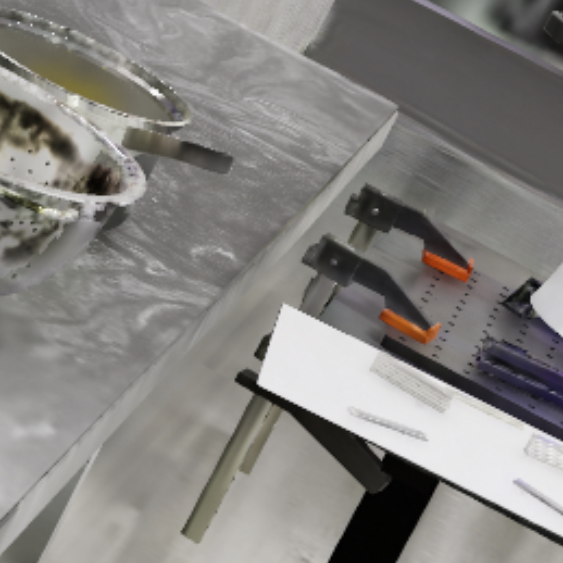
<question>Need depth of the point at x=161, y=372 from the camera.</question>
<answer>approximately 2.26 m</answer>
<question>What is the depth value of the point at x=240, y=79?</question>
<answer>approximately 3.03 m</answer>
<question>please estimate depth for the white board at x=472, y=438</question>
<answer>approximately 2.26 m</answer>
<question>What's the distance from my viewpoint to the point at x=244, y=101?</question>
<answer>approximately 2.97 m</answer>
